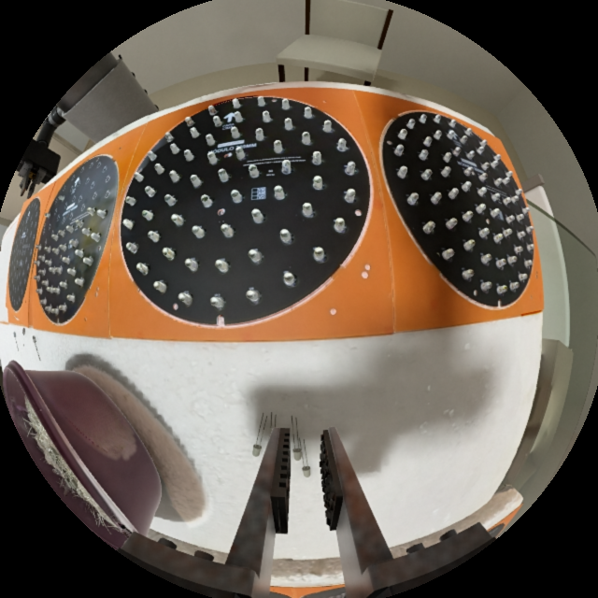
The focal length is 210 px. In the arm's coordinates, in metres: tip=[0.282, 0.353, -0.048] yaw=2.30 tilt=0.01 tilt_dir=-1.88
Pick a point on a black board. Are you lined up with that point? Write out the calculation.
Black board: at (274, 228)
Going straight down, the gripper lands at: (303, 410)
Offset right in the image: about -0.016 m
Offset up in the image: about 0.107 m
Image right, in the arm's axes = (cos(yaw), sin(yaw)) = (cos(2.30), sin(2.30)) = (-0.666, 0.746)
Image up, in the arm's axes = (-sin(yaw), cos(yaw)) = (-0.746, -0.666)
Move = offset right * image right + offset up * image up = -0.016 * (-0.666, 0.746) + 0.107 * (-0.746, -0.666) = (-0.069, -0.083) m
Goal = tip + move = (0.282, 0.353) + (-0.069, -0.083) = (0.213, 0.270) m
Length of the move = sqrt((-0.069)^2 + (-0.083)^2) = 0.108 m
Lined up (within 0.02 m)? 0.108 >= 0.02, so no
